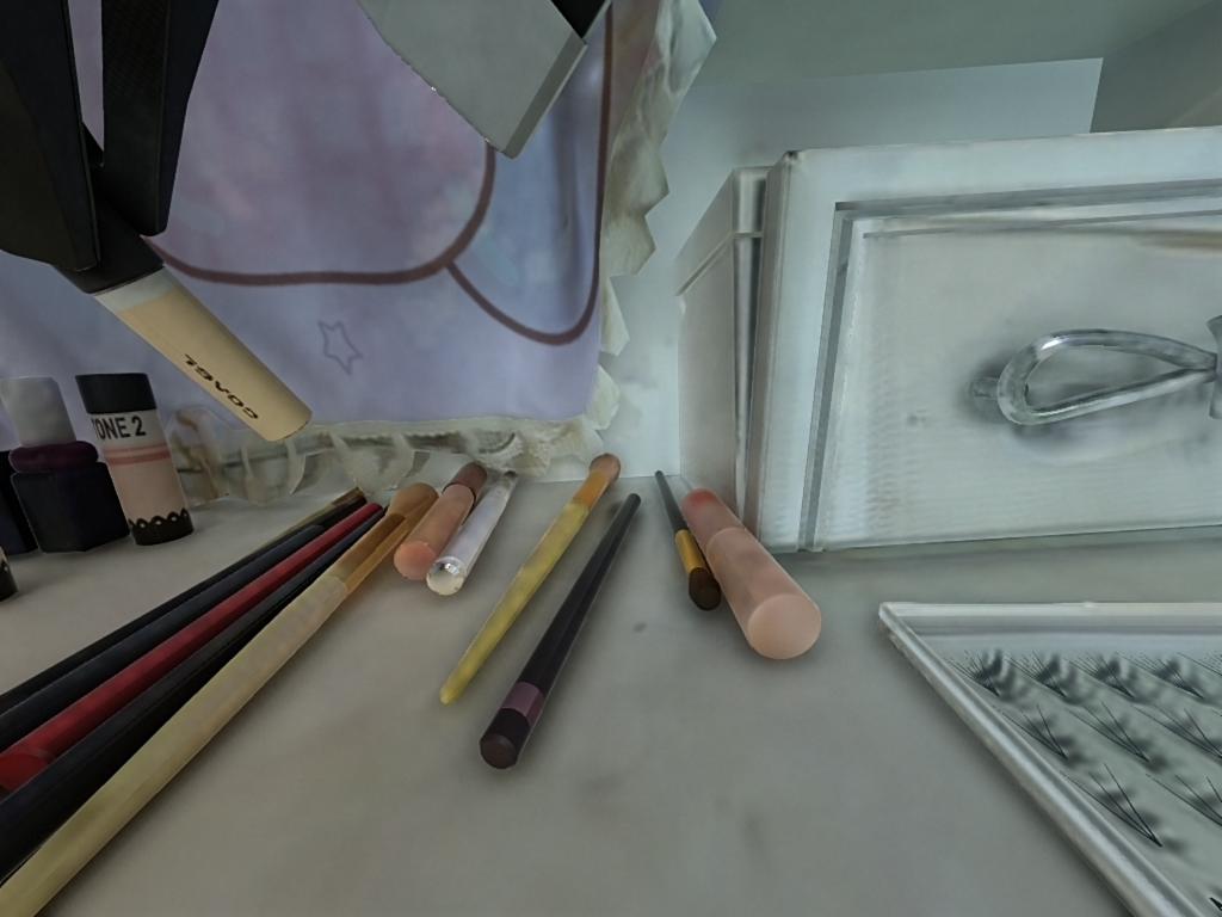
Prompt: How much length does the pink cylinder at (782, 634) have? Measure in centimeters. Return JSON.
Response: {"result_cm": 3.8}

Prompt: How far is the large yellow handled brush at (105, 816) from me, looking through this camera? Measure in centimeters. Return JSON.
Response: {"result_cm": 6.0}

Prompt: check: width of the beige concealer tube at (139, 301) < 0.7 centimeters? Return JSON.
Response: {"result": false}

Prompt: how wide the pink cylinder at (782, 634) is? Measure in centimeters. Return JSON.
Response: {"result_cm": 1.6}

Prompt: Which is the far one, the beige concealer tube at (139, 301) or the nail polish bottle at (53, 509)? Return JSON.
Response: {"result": "nail polish bottle"}

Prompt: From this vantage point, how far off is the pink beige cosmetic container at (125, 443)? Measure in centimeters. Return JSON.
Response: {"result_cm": 16.6}

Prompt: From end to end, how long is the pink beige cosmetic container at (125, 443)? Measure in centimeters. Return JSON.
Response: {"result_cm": 5.8}

